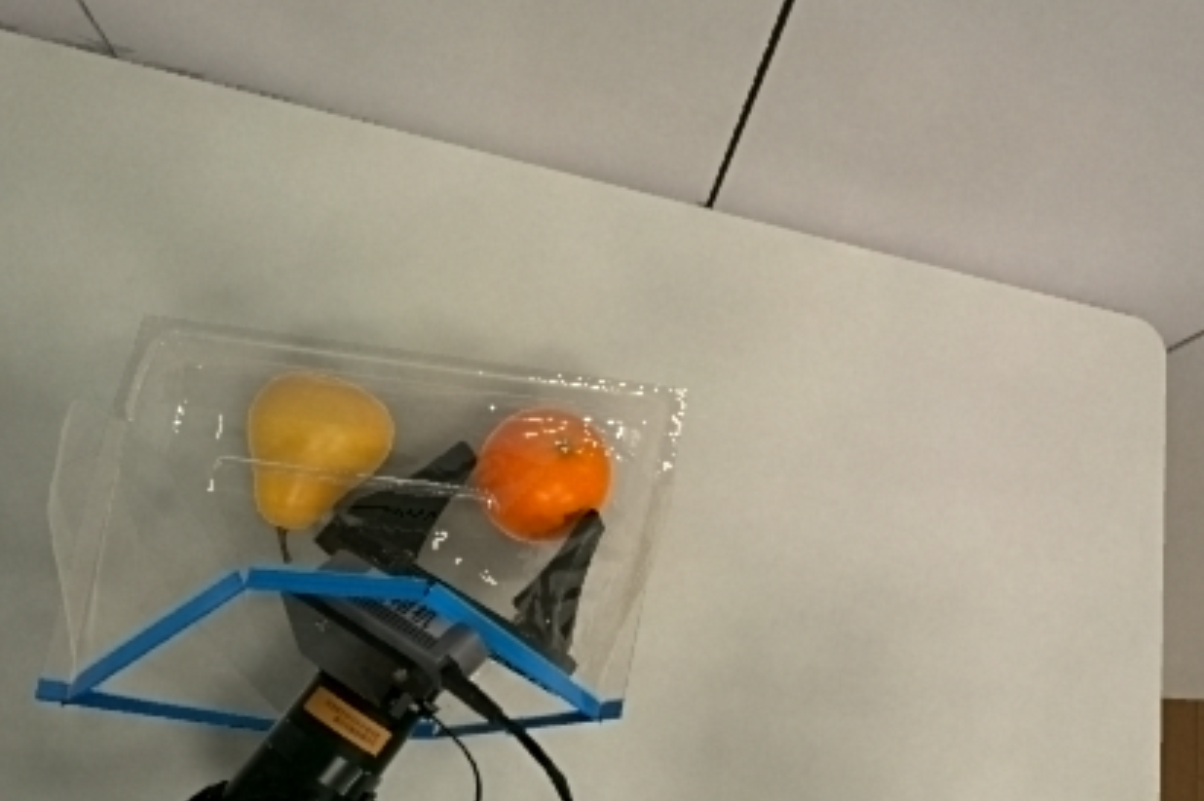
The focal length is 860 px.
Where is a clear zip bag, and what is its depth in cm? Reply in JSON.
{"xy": [454, 457], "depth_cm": 40.4}
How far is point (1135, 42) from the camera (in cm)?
42.1
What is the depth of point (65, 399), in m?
0.50
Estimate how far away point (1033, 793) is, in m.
0.56
